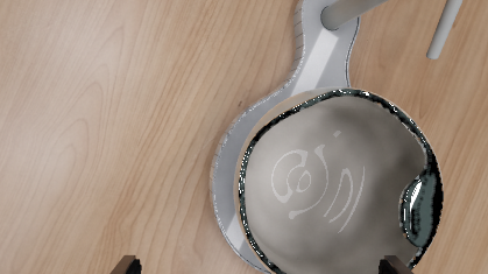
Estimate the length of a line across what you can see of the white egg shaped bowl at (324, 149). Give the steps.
True size ~ 12.0 cm
Edges: (234, 192), (443, 192)
Apparent size = 443 - 234 = 209 px
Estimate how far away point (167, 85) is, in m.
0.246
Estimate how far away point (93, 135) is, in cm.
23.5
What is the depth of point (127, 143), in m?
0.242
